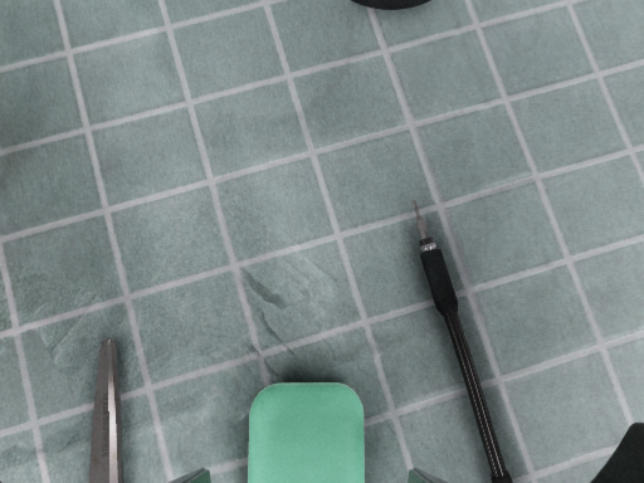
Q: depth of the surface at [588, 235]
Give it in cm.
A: around 20.5 cm
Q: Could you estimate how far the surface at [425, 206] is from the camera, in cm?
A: around 20.6 cm
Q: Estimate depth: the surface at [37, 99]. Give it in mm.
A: around 210 mm
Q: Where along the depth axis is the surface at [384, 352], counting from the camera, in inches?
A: around 7.7 in
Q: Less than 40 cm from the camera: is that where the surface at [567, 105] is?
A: yes
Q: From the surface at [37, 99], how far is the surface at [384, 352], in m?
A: around 0.190 m
